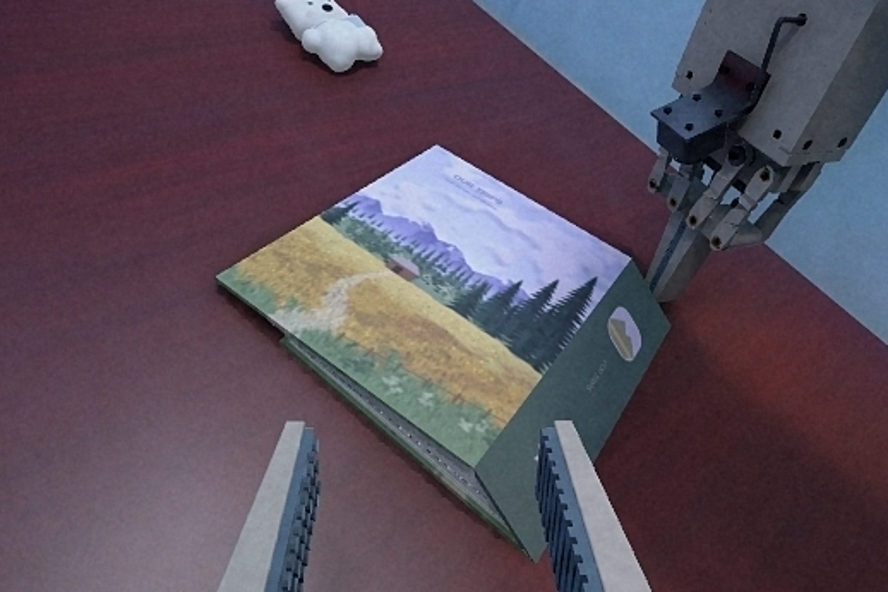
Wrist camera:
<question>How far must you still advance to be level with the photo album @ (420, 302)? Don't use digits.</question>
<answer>Sixteen centimetres</answer>
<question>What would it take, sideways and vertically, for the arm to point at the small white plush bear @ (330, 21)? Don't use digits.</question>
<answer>Six centimetres to the left, seven centimetres up</answer>
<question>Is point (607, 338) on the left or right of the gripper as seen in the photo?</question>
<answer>Right</answer>
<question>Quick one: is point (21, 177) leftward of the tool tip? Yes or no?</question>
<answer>Yes</answer>
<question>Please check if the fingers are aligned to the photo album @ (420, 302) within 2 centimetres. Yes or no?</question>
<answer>No</answer>
